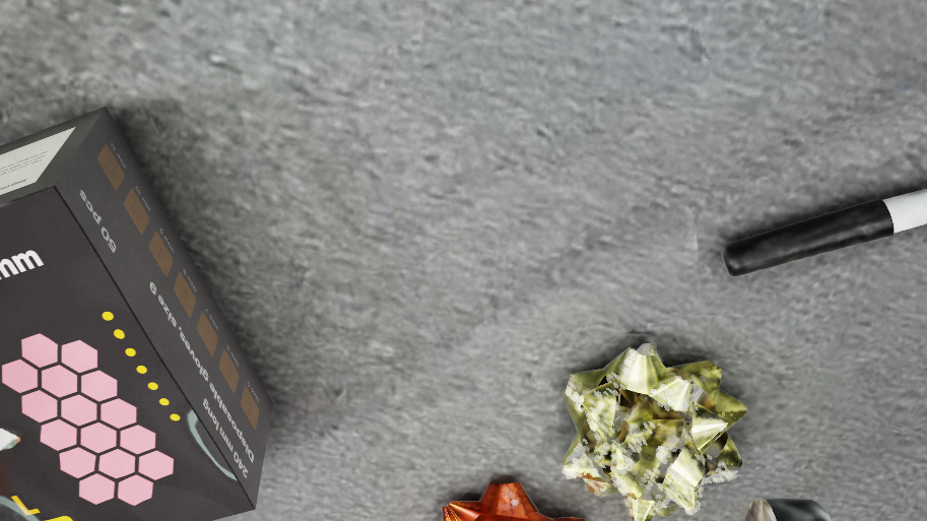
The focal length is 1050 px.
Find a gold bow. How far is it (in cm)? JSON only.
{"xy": [666, 438], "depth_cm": 37.2}
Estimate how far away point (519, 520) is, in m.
0.415
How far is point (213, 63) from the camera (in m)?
0.336
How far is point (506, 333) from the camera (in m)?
0.380
